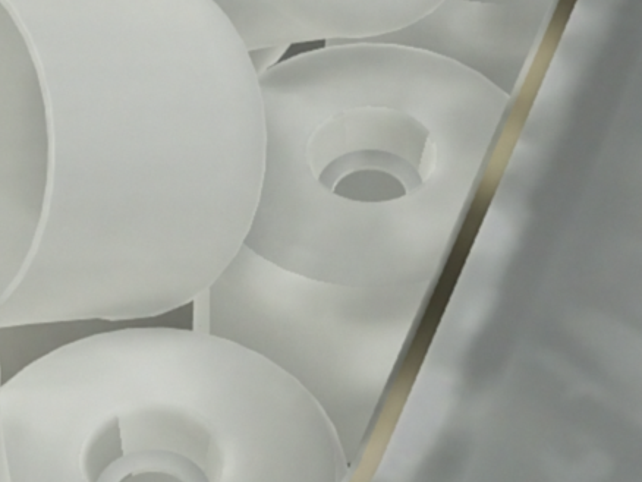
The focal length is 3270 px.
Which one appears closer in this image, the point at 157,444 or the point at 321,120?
the point at 157,444

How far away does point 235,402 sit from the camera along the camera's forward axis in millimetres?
500

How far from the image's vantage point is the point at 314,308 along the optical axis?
1.709 feet

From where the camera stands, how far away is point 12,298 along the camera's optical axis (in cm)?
48.6

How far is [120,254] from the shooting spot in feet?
1.623

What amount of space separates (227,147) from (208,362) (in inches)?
1.31

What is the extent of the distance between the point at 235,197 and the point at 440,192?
0.040 m

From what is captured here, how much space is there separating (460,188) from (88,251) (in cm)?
7.0

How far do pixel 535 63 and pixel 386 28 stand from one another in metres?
0.087

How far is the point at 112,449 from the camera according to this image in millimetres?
503

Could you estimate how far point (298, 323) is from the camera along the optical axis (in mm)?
525

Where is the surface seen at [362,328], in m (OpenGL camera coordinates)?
(0.007, -0.014, -0.523)

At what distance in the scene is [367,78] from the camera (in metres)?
0.543

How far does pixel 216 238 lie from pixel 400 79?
2.13 inches

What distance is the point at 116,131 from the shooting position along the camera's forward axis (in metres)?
0.486

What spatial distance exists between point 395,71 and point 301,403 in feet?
0.230

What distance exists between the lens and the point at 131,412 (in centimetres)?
50.0

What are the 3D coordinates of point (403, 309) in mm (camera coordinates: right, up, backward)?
(13, -11, -520)

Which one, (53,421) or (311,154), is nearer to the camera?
(53,421)

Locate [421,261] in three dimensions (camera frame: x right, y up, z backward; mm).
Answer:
(16, -3, -519)
